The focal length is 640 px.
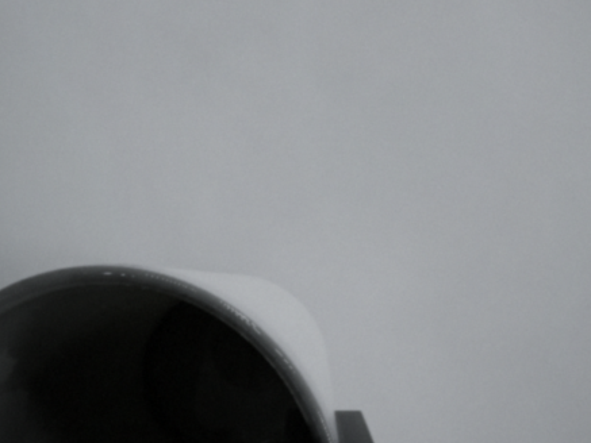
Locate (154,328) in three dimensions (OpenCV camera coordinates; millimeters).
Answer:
(-50, 38, 225)

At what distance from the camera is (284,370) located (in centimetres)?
10.7

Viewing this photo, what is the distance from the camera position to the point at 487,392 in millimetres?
365

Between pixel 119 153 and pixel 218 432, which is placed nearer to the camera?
pixel 218 432

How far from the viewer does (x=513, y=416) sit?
37.4 cm

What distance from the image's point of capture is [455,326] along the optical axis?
0.36 m

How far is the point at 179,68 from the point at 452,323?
201 mm

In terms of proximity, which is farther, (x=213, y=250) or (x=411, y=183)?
(x=411, y=183)

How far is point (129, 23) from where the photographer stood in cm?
27.6

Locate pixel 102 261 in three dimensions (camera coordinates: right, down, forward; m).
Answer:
(-0.078, 0.016, 0.257)

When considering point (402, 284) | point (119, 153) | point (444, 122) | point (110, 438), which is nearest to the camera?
point (110, 438)

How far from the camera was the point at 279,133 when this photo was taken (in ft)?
1.02

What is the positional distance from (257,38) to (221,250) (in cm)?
10.6

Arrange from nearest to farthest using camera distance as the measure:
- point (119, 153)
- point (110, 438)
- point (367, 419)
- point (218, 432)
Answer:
point (110, 438), point (218, 432), point (119, 153), point (367, 419)

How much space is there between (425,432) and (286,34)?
0.719ft

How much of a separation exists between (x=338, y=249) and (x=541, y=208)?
16.7cm

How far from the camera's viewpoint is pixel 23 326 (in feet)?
0.43

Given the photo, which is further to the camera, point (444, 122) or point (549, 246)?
point (549, 246)

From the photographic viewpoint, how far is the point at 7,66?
9.74 inches

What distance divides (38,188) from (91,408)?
0.323 ft

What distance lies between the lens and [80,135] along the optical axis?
0.849 feet

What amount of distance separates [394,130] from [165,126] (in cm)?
13.3

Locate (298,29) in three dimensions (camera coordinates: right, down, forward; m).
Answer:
(0.001, -0.098, 0.325)
